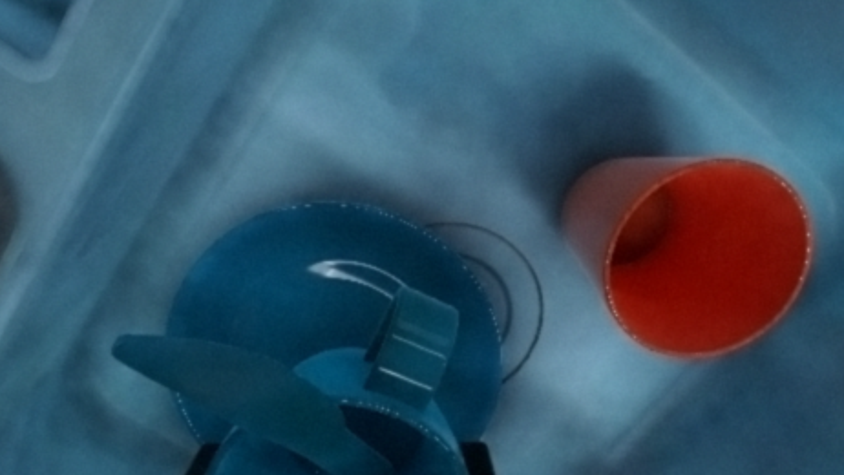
**Question:** Which direction, left or right, aligns the end effector with the orange cup at 660,280?
**Answer:** right

**Question:** Looking at this wrist-camera photo, should the end effector go up or down to be pointed right at the orange cup at 660,280?
**Answer:** up

**Question:** What forward advance puts the fingertips level with the orange cup at 660,280? [inches] No need to be exact. Leave out the unit.
**Answer:** 1

